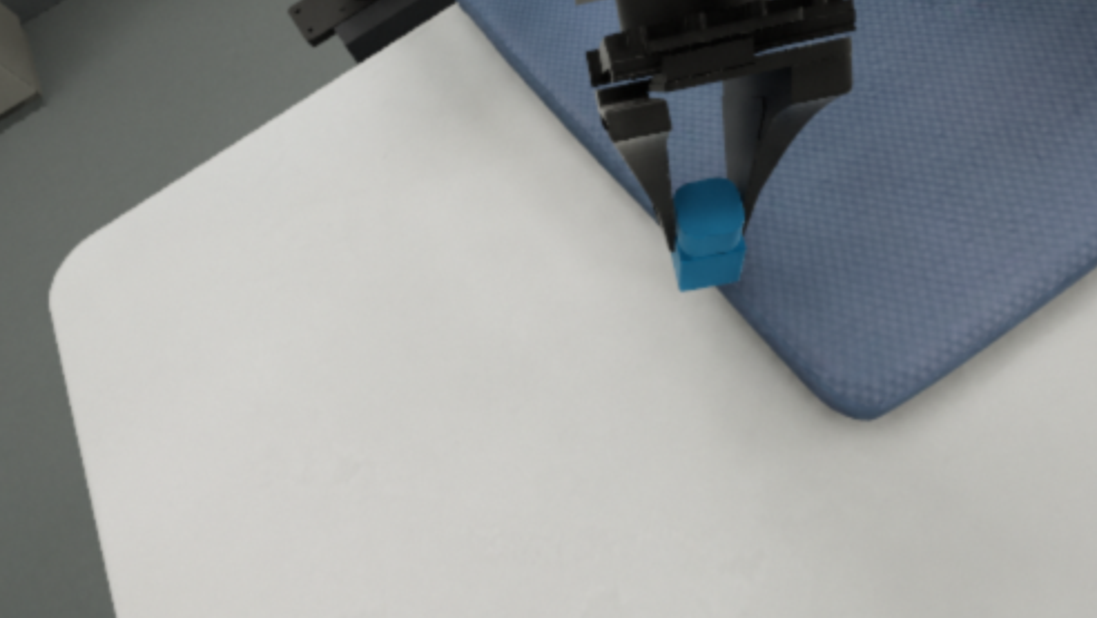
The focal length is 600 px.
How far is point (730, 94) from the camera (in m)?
0.28
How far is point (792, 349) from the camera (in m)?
0.32
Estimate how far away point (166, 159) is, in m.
1.62
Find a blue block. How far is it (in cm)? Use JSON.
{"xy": [699, 259], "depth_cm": 28.5}
